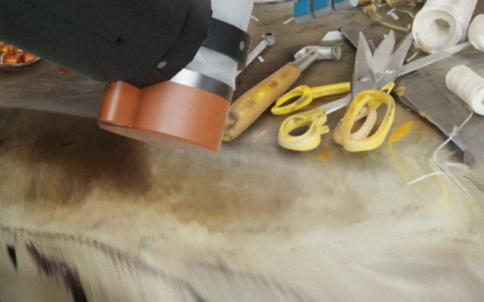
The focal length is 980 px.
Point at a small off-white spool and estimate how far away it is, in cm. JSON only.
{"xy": [464, 78], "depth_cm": 95.5}
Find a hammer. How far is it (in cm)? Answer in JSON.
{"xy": [277, 82], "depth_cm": 107.8}
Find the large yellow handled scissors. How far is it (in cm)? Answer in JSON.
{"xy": [362, 81], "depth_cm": 102.1}
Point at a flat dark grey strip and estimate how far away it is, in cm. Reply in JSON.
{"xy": [434, 104], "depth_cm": 96.5}
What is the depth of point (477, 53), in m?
1.08
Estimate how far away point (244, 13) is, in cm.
68.0
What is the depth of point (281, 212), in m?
0.96
